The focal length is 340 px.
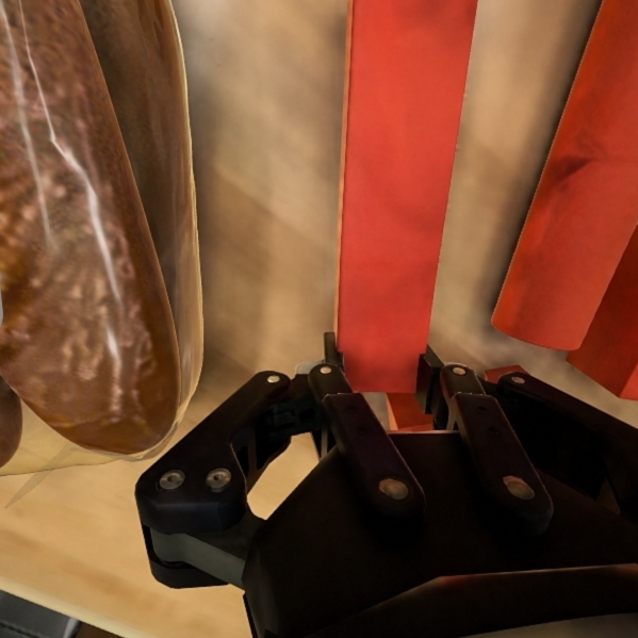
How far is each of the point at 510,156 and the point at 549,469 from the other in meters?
0.129

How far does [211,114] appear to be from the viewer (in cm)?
14.9

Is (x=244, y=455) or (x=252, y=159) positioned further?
(x=252, y=159)

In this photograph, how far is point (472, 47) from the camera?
140 mm

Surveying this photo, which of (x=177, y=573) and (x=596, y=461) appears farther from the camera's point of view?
(x=596, y=461)

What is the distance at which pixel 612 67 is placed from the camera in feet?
0.390

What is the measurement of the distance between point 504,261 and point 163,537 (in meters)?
0.176

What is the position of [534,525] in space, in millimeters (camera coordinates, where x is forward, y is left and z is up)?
(64, -40, -38)

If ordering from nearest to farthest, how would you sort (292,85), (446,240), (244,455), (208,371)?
1. (244,455)
2. (292,85)
3. (446,240)
4. (208,371)

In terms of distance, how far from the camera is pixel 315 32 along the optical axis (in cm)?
13.9

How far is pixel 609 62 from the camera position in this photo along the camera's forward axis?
0.119m

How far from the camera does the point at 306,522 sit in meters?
0.067

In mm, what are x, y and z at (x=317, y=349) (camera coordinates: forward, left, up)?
(188, 1, -17)

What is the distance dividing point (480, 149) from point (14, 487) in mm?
340

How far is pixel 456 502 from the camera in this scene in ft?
0.238

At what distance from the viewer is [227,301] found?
0.178 meters

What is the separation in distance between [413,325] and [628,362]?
4.01 inches
